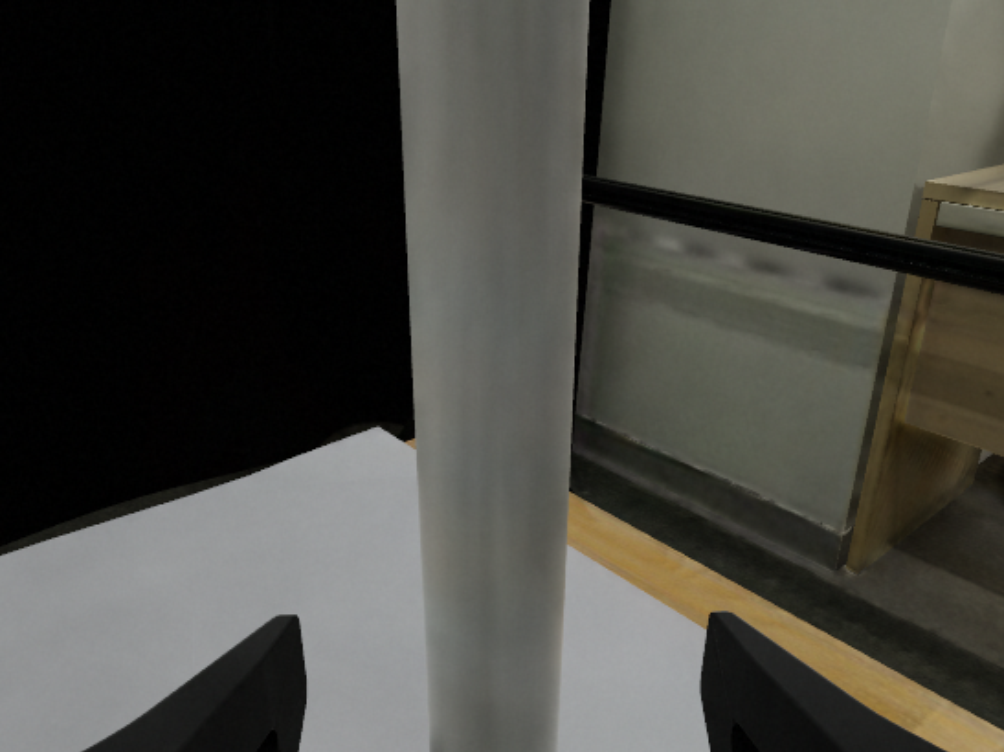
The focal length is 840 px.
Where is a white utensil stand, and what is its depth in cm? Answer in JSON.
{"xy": [476, 61], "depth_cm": 7.6}
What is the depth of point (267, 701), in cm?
9.5
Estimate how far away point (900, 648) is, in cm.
140.2
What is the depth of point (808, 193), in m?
1.45
